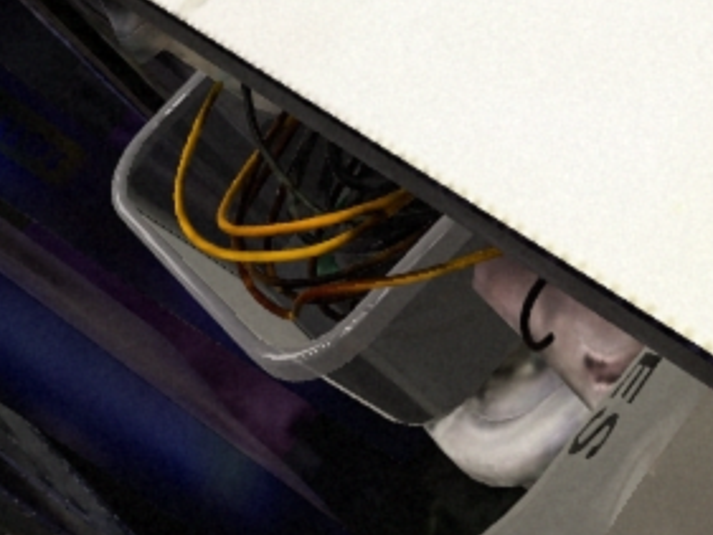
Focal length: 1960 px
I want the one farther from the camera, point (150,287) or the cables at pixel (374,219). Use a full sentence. Looking at point (150,287) and the cables at pixel (374,219), the one further back is point (150,287).
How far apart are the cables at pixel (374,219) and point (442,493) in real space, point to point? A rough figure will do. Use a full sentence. From the cables at pixel (374,219) to point (442,493) it is 83 centimetres.
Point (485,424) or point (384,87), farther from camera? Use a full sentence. In this photo, of point (485,424) and point (384,87), the more distant one is point (485,424).
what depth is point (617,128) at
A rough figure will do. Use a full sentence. The z-distance from the camera to point (617,128) is 61 centimetres.
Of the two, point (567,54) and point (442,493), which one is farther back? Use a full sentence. Between point (442,493) and point (567,54), the one that lies farther from the camera is point (442,493).
